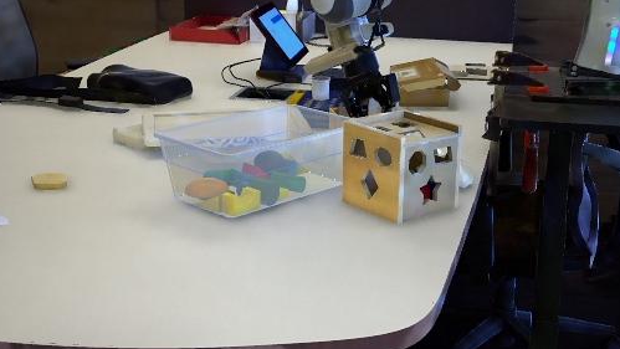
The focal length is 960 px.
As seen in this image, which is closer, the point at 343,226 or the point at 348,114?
the point at 343,226

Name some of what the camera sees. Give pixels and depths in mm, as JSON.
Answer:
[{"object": "tablet screen", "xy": [285, 55], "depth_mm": 2507}, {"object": "wooden shape sorter cube", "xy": [365, 179], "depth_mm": 1643}, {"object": "black bag", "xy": [164, 83], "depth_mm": 2319}, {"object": "clear plastic box", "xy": [241, 181], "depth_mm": 1527}]

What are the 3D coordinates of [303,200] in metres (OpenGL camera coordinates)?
(-0.010, -0.044, -1.638)

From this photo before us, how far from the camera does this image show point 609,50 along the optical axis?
1.720m

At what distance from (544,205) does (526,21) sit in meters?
1.791

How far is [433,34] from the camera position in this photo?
3.306 meters

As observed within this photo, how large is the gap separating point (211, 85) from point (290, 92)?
21.7cm

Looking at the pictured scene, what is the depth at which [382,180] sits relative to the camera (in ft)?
5.053

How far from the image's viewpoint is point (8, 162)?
1.837 meters

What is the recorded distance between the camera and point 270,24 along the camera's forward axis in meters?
2.561

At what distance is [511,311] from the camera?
8.408 feet

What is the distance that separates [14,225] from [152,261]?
0.274m

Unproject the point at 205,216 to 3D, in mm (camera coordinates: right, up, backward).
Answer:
(-168, -68, -1556)

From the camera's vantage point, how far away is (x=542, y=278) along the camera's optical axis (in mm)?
1903

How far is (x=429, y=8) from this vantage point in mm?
3283

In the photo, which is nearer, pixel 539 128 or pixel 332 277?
pixel 332 277

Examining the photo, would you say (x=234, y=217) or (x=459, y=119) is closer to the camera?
(x=234, y=217)

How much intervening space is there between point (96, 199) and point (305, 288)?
0.507 meters
